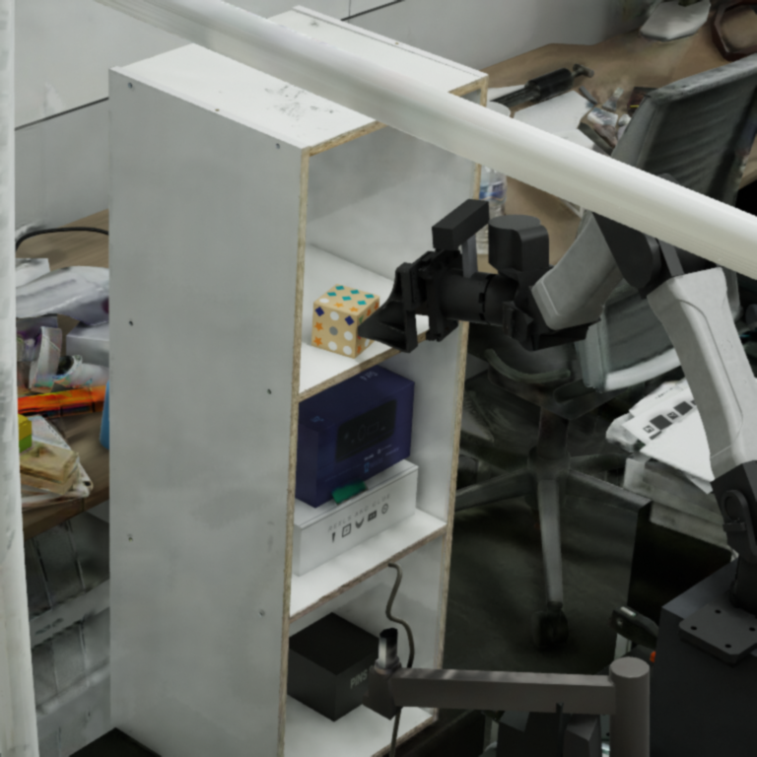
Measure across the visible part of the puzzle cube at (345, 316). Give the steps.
Real size ≈ 8.0 cm
Opposite edges: (335, 353), (353, 288)
Size in the image = sqrt((353 - 335)^2 + (353 - 288)^2) = 67 px
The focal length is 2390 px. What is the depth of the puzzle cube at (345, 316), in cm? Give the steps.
Depth = focal length * real size / size in the image = 2390 * 8.0 / 67 = 285.4 cm
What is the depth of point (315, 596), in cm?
282.9
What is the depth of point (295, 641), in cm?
313.1
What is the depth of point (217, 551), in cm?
282.3
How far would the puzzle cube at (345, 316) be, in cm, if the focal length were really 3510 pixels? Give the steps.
Depth = focal length * real size / size in the image = 3510 * 8.0 / 67 = 419.1 cm
